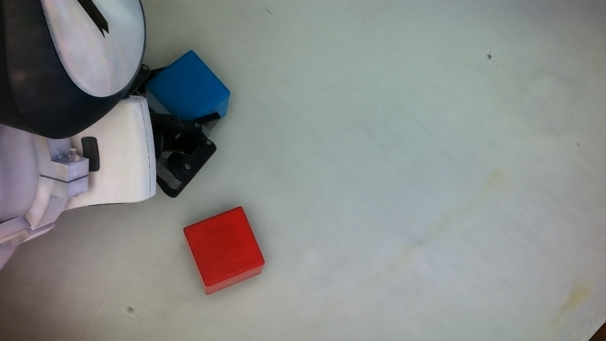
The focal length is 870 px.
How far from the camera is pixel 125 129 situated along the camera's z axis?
1.693 feet

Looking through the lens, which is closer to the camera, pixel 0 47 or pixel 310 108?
pixel 0 47

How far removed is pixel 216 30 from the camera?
2.560 ft

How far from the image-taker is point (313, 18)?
0.794m

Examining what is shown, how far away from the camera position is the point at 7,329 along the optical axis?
690 mm

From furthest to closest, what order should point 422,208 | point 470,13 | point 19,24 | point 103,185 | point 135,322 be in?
point 470,13, point 422,208, point 135,322, point 103,185, point 19,24

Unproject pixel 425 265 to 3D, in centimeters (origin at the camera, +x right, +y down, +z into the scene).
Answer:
(10.5, 8.1, 74.0)

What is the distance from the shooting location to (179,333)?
0.703 metres

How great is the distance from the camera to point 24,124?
0.406 m

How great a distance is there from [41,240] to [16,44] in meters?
0.363

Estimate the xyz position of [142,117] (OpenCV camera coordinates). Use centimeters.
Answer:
(-9.6, -3.2, 52.0)

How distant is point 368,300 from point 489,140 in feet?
0.602

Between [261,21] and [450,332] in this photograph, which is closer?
[450,332]

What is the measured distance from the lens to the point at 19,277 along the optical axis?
702 mm

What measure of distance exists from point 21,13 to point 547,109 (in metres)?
0.541

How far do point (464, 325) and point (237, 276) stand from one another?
0.199m

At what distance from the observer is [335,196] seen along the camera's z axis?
74.8cm

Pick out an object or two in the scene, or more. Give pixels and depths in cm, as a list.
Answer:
- red cube (234, 257): 67.4 cm
